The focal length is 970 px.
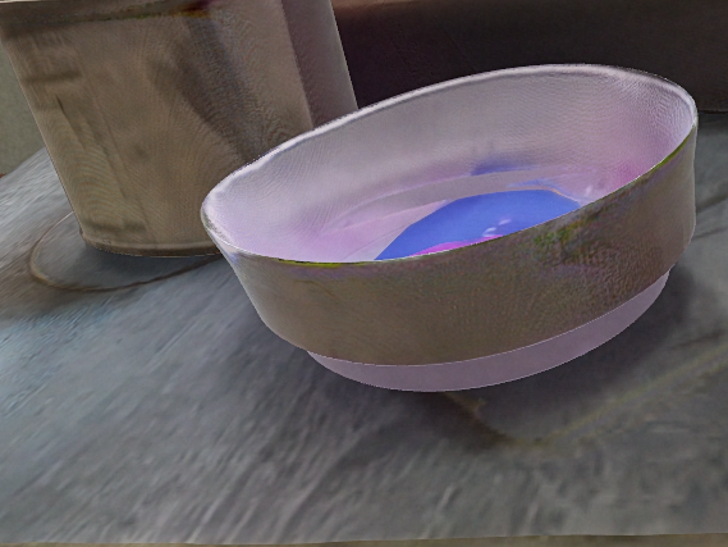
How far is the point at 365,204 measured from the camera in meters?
0.256

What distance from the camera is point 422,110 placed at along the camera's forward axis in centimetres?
25.6

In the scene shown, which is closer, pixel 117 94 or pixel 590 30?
pixel 117 94

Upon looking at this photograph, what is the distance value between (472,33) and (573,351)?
0.512 ft

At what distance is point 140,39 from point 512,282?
0.135 meters

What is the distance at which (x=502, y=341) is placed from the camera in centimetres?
17.1

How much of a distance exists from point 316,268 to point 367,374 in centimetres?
3.1

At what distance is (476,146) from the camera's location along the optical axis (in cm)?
25.5

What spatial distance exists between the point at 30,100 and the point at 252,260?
0.137 metres

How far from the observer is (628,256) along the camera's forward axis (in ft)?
0.569

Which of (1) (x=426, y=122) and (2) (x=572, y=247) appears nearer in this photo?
(2) (x=572, y=247)

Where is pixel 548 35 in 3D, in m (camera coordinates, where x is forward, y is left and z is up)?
(0.295, -0.056, 0.072)

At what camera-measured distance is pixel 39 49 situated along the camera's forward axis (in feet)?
0.852

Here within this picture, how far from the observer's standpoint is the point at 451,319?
0.168 m

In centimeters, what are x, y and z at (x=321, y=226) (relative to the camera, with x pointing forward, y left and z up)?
(24.9, 1.1, 1.2)

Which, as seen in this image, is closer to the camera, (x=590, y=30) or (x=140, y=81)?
(x=140, y=81)

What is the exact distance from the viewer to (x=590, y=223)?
0.538ft

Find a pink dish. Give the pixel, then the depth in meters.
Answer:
[525,123], 0.248 meters
